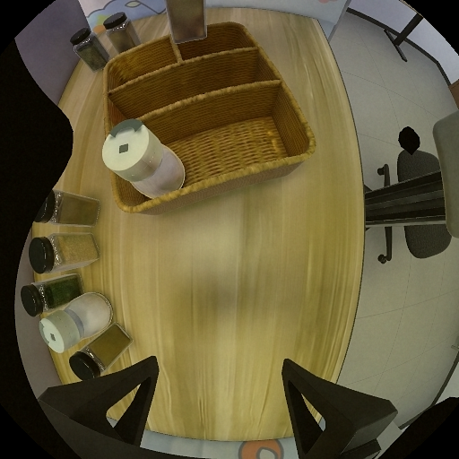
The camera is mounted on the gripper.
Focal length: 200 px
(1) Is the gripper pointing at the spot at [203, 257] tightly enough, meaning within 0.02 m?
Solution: no
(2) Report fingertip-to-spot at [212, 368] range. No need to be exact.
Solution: 0.19 m
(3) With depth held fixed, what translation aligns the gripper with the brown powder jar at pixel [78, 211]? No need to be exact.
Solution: left by 0.19 m, then up by 0.10 m
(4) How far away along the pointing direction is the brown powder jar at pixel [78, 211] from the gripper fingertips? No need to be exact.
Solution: 0.11 m
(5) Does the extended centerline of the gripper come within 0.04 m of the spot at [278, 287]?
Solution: no
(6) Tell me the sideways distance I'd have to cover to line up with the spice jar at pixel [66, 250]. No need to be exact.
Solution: left by 0.19 m
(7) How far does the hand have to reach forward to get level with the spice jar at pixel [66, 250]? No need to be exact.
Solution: 0.09 m
